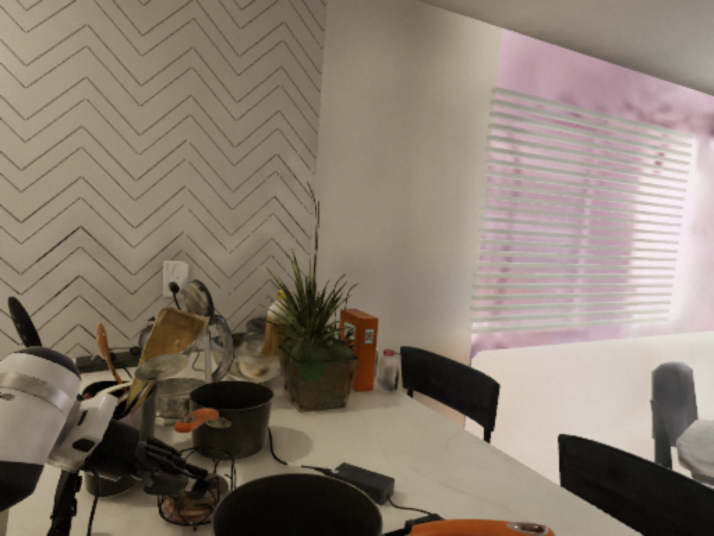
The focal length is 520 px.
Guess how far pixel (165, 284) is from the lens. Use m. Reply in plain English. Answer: Roughly 1.70 m.
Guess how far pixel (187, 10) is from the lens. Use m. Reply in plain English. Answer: Roughly 1.64 m.
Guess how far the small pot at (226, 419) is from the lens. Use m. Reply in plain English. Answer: Roughly 1.01 m.
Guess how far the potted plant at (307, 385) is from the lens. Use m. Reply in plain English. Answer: Roughly 1.29 m.
